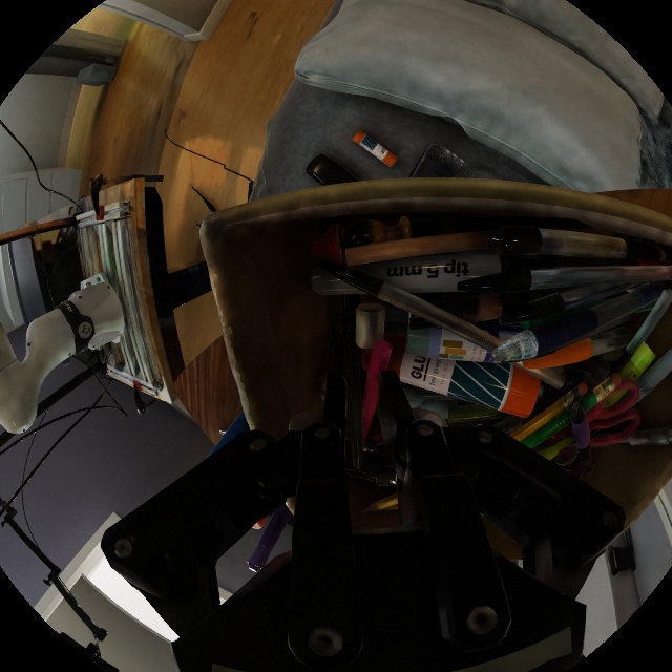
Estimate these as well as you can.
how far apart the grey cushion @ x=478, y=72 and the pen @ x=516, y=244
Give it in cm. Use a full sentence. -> From the grey cushion @ x=478, y=72 to the pen @ x=516, y=244 it is 44.5 cm.
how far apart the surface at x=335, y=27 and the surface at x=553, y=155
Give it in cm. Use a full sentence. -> From the surface at x=335, y=27 to the surface at x=553, y=155 it is 45.3 cm.
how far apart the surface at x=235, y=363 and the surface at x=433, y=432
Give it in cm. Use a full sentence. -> From the surface at x=235, y=363 to the surface at x=433, y=432 it is 7.1 cm.
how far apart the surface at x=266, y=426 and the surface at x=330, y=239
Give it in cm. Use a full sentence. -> From the surface at x=266, y=426 to the surface at x=330, y=239 it is 8.4 cm.
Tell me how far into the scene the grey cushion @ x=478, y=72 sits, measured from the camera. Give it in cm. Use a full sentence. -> The estimated depth of the grey cushion @ x=478, y=72 from the camera is 25.8 cm.
